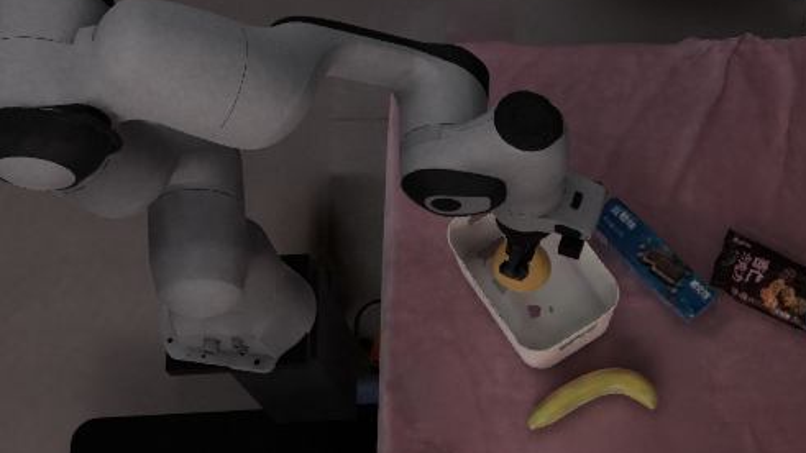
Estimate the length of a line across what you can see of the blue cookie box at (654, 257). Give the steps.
Actual size ~ 6.1 cm
Endpoints: (637, 276), (666, 246)
Size in the image = sqrt((666 - 637)**2 + (276 - 246)**2) = 42 px
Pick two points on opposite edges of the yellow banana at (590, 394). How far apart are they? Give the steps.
Actual size ~ 16.2 cm
Endpoints: (538, 404), (653, 384)
Size in the image = sqrt((653 - 538)**2 + (404 - 384)**2) = 117 px
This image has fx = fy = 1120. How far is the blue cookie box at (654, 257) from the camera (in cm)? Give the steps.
Distance from the camera = focal length * actual size / size in the image = 1120 * 6.1 / 42 = 162.7 cm
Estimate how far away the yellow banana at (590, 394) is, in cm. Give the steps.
Distance from the camera = focal length * actual size / size in the image = 1120 * 16.2 / 117 = 155.1 cm
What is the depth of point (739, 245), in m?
1.646
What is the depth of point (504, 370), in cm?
161.0
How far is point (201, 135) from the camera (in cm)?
101.6
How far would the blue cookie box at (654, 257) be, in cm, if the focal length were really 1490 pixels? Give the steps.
Distance from the camera = focal length * actual size / size in the image = 1490 * 6.1 / 42 = 216.4 cm
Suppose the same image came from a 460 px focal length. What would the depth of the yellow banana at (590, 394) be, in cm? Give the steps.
Distance from the camera = focal length * actual size / size in the image = 460 * 16.2 / 117 = 63.7 cm
